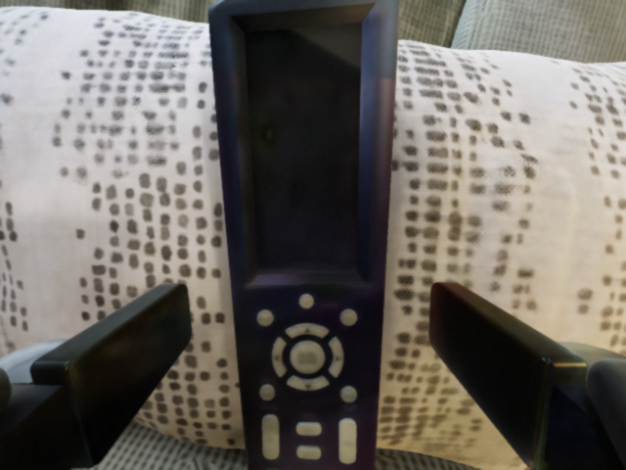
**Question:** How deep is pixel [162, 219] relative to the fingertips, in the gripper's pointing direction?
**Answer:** 0.9 in

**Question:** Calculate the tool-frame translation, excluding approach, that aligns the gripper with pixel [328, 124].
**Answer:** 0.3 in right, then 2.4 in up

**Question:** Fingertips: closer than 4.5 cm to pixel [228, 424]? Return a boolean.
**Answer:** false

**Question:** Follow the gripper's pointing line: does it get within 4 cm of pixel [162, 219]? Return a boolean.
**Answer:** false

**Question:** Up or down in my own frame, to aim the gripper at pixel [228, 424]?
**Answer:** down

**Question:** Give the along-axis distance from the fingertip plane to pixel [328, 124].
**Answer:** 0.2 in

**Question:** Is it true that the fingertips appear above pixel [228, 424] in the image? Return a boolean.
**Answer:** true

